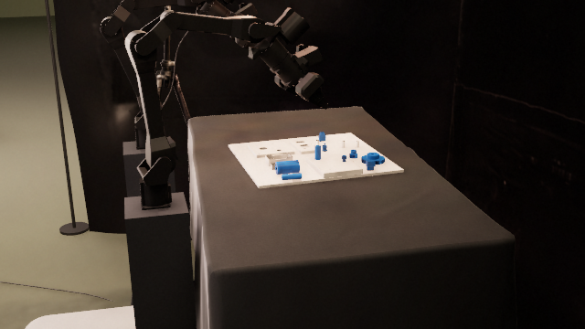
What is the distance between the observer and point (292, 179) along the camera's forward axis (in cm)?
172.8

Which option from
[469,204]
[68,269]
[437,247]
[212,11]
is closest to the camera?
[437,247]

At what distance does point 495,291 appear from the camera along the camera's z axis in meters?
1.393

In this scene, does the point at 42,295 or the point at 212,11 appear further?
the point at 42,295

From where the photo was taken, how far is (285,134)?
7.070 feet

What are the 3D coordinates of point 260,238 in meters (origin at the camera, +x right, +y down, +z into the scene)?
(-0.066, 0.151, 1.403)

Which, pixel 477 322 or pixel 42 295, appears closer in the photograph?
pixel 477 322

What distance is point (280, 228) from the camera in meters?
1.450

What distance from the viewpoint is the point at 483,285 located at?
54.46 inches

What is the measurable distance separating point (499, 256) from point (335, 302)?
0.340 m

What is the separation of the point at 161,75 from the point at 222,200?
2.894 feet

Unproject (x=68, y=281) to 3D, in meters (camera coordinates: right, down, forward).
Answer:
(-0.924, 0.483, 2.852)

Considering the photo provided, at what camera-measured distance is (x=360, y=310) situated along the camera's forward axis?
134.7 cm

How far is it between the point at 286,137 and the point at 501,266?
35.76 inches

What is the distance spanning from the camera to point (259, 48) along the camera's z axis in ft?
5.159

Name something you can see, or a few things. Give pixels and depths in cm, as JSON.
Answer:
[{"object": "large blue cylinder", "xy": [283, 166], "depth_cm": 175.2}]

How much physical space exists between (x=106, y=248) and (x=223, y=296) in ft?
6.593

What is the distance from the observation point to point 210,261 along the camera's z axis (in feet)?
4.311
